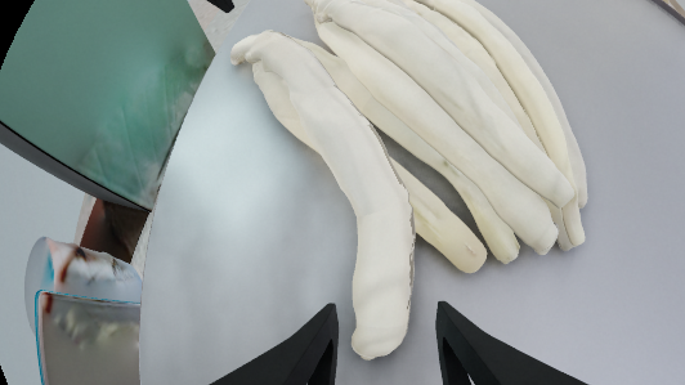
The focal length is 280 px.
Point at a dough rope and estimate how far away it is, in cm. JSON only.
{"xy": [392, 92], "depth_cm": 19.7}
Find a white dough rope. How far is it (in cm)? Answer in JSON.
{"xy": [451, 95], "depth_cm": 17.7}
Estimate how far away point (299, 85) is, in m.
0.187
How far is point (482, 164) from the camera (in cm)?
18.1
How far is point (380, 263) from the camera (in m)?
0.157
